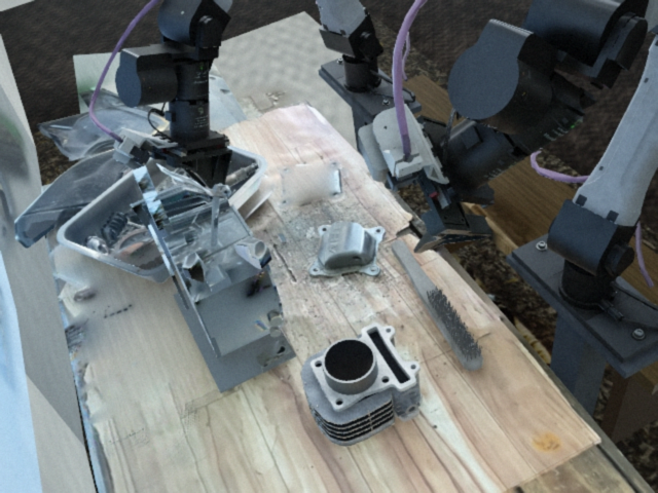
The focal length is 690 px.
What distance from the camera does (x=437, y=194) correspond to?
57.4cm

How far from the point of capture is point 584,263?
0.772m

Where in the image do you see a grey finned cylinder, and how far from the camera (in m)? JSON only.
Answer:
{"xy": [369, 376], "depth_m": 0.734}

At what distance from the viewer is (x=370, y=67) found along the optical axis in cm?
122.4

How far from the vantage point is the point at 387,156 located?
0.529 meters

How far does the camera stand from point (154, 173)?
1146 mm

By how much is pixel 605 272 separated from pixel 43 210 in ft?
2.810

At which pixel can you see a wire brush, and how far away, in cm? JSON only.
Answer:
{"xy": [444, 315], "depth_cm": 86.1}

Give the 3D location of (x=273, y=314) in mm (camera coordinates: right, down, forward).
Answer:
(-64, 79, 798)

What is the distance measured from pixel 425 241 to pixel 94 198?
26.77 inches

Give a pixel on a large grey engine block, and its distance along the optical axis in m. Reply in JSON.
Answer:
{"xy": [226, 249], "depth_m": 0.776}

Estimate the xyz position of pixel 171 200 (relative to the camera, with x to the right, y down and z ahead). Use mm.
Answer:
(-198, -57, 862)

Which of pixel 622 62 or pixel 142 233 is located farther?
pixel 142 233

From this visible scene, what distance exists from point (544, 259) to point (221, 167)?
48.2 cm

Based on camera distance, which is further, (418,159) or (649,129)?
(649,129)

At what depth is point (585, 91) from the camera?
0.572 m

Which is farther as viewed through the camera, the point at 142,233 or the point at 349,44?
the point at 349,44

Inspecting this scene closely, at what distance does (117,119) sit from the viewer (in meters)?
1.445

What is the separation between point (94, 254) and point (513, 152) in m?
0.653

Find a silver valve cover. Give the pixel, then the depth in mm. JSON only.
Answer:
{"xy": [337, 254], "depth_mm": 952}

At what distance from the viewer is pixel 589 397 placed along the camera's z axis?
102.1 cm
